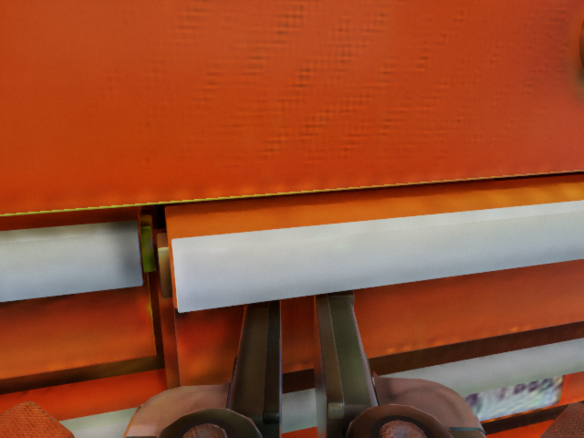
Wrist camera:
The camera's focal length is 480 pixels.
(1) Compare the depth of the spot at pixel (411, 338) and the spot at pixel (524, 19). Which is farther? Tell me briefly.
Solution: The spot at pixel (411, 338), by depth.
(2) Work out how far the spot at pixel (438, 94) is from the spot at pixel (226, 376). Tell me briefly.
Solution: ~7.0 cm
(3) What's the as-the-crow-flies distance from the spot at pixel (524, 19) to the spot at pixel (428, 354)? Tell me briefly.
Solution: It's about 7.5 cm.
(4) What is the depth separation between the spot at pixel (230, 282) and the spot at pixel (428, 354), the farther of the two? Tell me briefly.
Solution: by 3.9 cm
